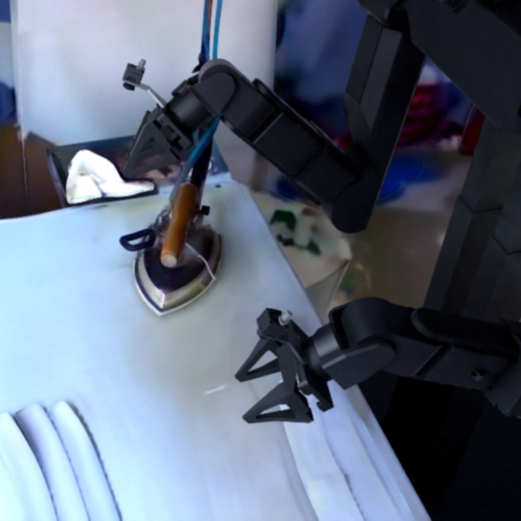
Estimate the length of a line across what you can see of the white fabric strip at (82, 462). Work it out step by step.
Real span ≈ 3.4 cm
Edges: (72, 467), (97, 457)
Span in the image = √((97 - 72)² + (467 - 457)²) = 27 px
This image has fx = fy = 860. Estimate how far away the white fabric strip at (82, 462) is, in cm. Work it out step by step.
Distance from the camera = focal length × real span / span in the image = 860 × 3.4 / 27 = 108.3 cm
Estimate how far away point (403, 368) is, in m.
1.00
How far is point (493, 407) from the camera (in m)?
1.81
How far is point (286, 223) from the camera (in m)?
2.05
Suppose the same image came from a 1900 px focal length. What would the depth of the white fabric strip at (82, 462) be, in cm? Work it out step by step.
Distance from the camera = focal length × real span / span in the image = 1900 × 3.4 / 27 = 239.3 cm
